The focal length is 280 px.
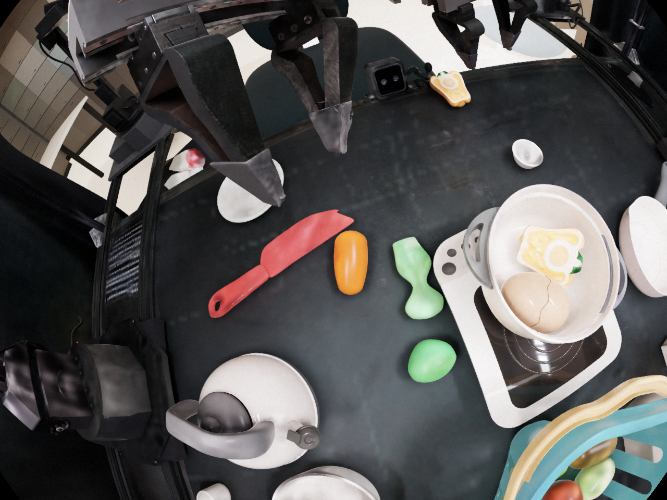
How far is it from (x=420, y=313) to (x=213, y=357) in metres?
0.234

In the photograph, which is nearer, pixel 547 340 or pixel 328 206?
pixel 547 340

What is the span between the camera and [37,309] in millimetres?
270

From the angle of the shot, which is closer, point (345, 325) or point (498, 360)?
point (498, 360)

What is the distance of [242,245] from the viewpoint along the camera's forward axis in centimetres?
32.5

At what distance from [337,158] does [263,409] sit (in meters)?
0.285

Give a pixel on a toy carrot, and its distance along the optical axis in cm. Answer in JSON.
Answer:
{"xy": [355, 258], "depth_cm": 24.6}

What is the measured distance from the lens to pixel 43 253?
0.986 feet

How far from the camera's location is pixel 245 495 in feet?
0.711

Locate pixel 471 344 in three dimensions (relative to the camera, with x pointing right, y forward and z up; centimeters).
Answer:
(11.0, 19.3, -7.5)

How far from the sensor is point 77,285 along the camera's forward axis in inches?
14.84

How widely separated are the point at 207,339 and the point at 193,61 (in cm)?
30.6

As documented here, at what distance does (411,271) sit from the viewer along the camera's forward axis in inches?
9.60

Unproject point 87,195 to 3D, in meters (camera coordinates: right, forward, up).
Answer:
(-0.560, 0.443, 0.125)

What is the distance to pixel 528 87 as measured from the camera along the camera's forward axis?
291 millimetres

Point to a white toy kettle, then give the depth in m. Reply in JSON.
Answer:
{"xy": [245, 378], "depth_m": 0.208}

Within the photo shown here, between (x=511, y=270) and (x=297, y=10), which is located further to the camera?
(x=511, y=270)

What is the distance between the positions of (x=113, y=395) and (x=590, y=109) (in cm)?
74.0

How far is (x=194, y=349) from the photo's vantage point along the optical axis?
0.296m
